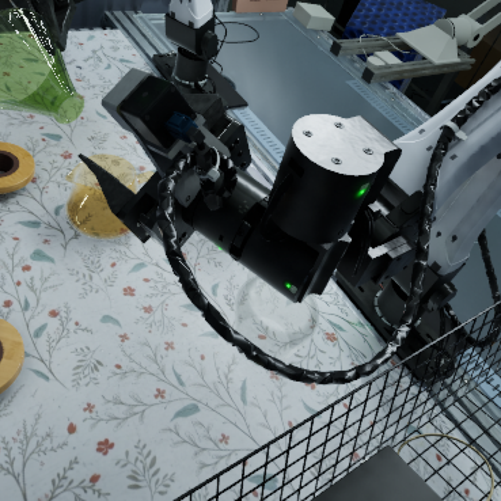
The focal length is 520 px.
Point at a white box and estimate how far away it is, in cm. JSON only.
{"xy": [303, 12], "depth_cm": 138.1}
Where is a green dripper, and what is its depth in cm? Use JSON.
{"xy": [29, 60], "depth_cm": 42.0}
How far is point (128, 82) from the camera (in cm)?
30.9
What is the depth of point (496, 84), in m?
0.390
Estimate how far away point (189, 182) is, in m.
0.352
